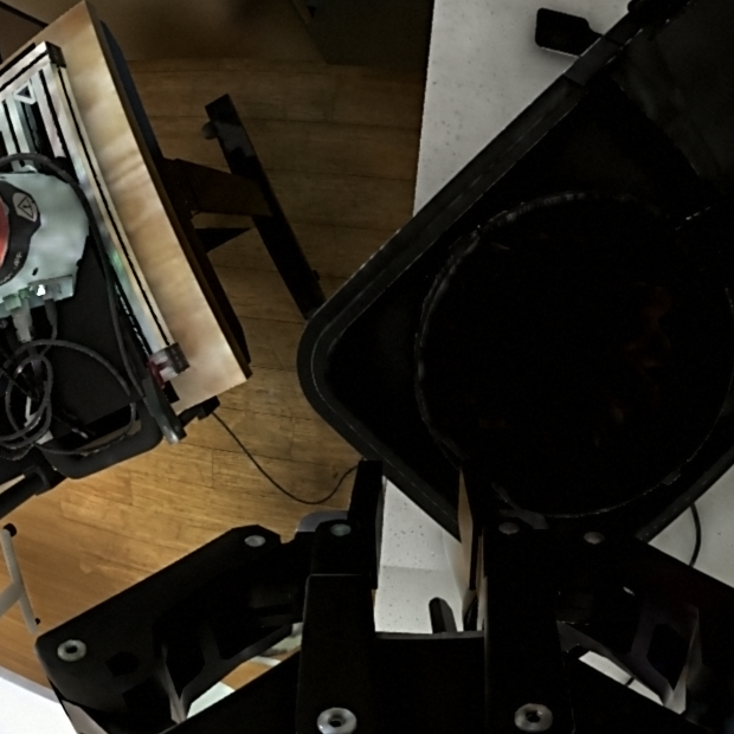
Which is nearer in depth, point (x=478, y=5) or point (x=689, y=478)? point (x=689, y=478)
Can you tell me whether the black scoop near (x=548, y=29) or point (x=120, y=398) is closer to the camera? the black scoop near (x=548, y=29)
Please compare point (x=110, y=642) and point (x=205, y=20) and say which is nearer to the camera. point (x=110, y=642)
